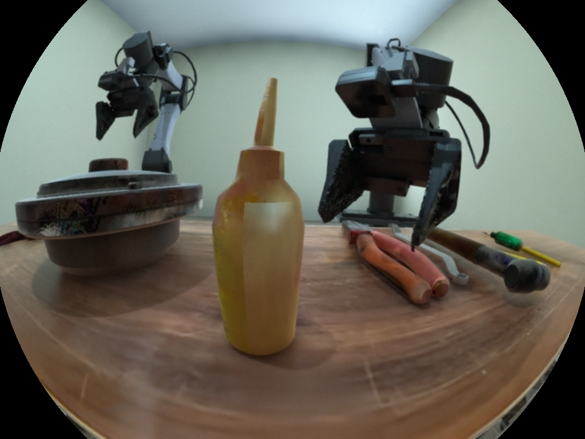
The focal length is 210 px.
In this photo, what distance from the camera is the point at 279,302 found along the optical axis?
72 millimetres

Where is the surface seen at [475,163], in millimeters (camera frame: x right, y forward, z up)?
(258, 203, 78)

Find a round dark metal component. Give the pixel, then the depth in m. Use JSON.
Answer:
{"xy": [82, 236], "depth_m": 0.077}

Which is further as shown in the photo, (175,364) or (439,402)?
(175,364)

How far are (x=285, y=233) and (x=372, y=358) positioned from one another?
0.07 meters

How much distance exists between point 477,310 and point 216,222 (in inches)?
6.78

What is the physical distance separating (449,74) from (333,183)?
0.18 m

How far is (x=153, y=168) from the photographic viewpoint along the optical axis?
1.532 feet

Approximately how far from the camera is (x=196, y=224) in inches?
12.45

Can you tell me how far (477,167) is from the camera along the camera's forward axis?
0.18 meters

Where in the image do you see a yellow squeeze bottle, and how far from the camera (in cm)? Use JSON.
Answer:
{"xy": [251, 257], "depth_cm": 6.5}

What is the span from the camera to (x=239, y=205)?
6.5cm

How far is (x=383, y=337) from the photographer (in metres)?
0.09

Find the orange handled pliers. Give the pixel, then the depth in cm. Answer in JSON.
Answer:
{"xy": [400, 278], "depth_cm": 13.0}

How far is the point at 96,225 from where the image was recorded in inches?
3.22

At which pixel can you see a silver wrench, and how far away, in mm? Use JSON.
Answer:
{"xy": [457, 278], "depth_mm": 135}

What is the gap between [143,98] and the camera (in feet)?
0.86

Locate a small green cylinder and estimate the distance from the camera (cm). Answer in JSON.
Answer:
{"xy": [508, 239], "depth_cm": 19.9}

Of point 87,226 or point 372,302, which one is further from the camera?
point 372,302

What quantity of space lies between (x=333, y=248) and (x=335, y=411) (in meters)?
0.19

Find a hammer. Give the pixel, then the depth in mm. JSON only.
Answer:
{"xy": [497, 260], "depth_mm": 120}

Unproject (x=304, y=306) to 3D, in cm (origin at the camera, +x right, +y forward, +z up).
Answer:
(0.8, 12.1, -5.4)
